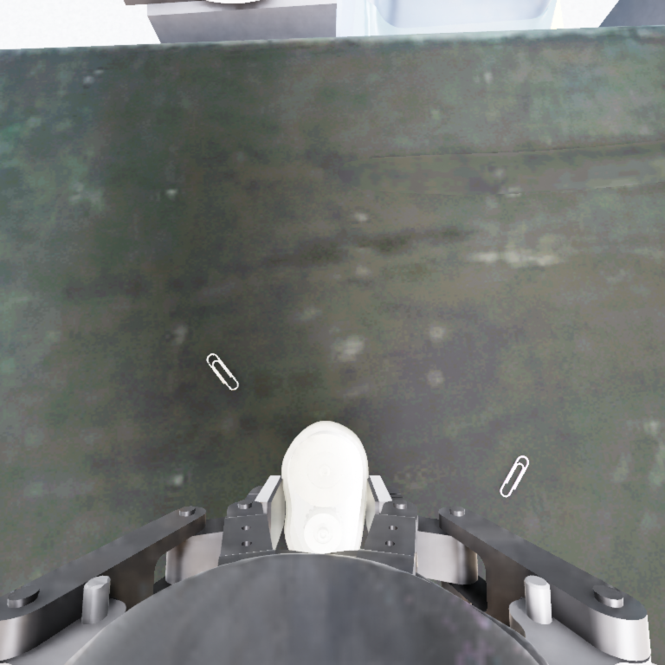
From this vantage point, how far off is the white correction tape dispenser at column 331, row 498? No need to be exact. Answer: Looks like 16 cm.
From the viewpoint of this shot, is pixel column 198, row 662 under 1 cm away? (yes/no) Answer: No
How far would I have to move to get from pixel column 56, row 663 to the white correction tape dispenser at column 331, row 498 in a straight line? No need to be exact. Answer: They're about 11 cm apart.
Can you tell me whether pixel column 237, row 2 or pixel column 56, row 663 is closer to the camera? Answer: Pixel column 56, row 663 is closer.
Give the 3D distance separating pixel column 237, row 2 and pixel column 444, row 22. No need to be exact. Answer: About 29 cm apart.
